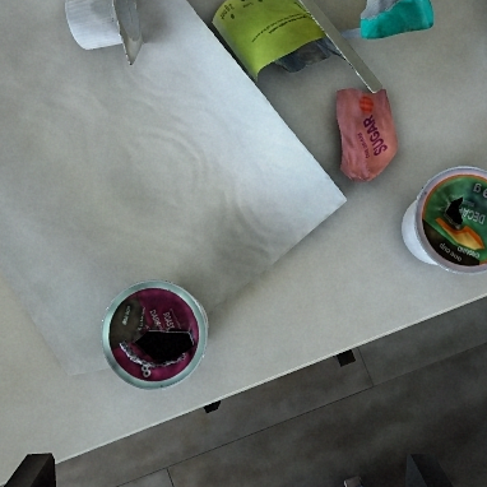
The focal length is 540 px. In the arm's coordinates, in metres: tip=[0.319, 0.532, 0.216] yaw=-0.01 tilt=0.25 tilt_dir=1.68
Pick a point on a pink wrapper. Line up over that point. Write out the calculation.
Pink wrapper: pixel (363, 110)
Where the gripper would land: (249, 368)
Error right in the picture ≈ 0.063 m
Error up in the picture ≈ 0.142 m
Picture right, in the arm's axes = (cos(yaw), sin(yaw)) = (cos(-0.01), sin(-0.01)) = (1.000, -0.010)
Picture up, in the arm's axes = (-sin(yaw), cos(yaw)) = (0.010, 1.000)
Move = error right * picture right + error up * picture up = 0.063 * (1.000, -0.010) + 0.142 * (0.010, 1.000) = (0.064, 0.141) m
New position = tip + move = (0.319, 0.532) + (0.064, 0.141) = (0.383, 0.673) m
Distance to move = sqrt(0.064^2 + 0.141^2) = 0.155 m
Lined up before the move (within 0.02 m)? 0.155 >= 0.02, so no
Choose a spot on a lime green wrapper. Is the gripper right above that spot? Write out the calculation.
Lime green wrapper: pixel (259, 24)
Where the gripper would land: (249, 368)
Error right in the picture ≈ 0.006 m
Error up in the picture ≈ 0.186 m
Picture right, in the arm's axes = (cos(yaw), sin(yaw)) = (cos(-0.01), sin(-0.01)) = (1.000, -0.010)
Picture up, in the arm's axes = (-sin(yaw), cos(yaw)) = (0.010, 1.000)
Move = error right * picture right + error up * picture up = 0.006 * (1.000, -0.010) + 0.186 * (0.010, 1.000) = (0.008, 0.186) m
New position = tip + move = (0.319, 0.532) + (0.008, 0.186) = (0.327, 0.718) m
Distance to move = sqrt(0.008^2 + 0.186^2) = 0.186 m
Lined up (within 0.02 m)? 0.186 >= 0.02, so no
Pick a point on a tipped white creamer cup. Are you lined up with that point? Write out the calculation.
Tipped white creamer cup: pixel (112, 3)
Where the gripper would land: (249, 368)
Error right in the picture ≈ -0.067 m
Error up in the picture ≈ 0.186 m
Picture right, in the arm's axes = (cos(yaw), sin(yaw)) = (cos(-0.01), sin(-0.01)) = (1.000, -0.010)
Picture up, in the arm's axes = (-sin(yaw), cos(yaw)) = (0.010, 1.000)
Move = error right * picture right + error up * picture up = -0.067 * (1.000, -0.010) + 0.186 * (0.010, 1.000) = (-0.065, 0.187) m
New position = tip + move = (0.319, 0.532) + (-0.065, 0.187) = (0.254, 0.719) m
Distance to move = sqrt((-0.065)^2 + 0.187^2) = 0.198 m
Lined up (within 0.02 m)? 0.198 >= 0.02, so no
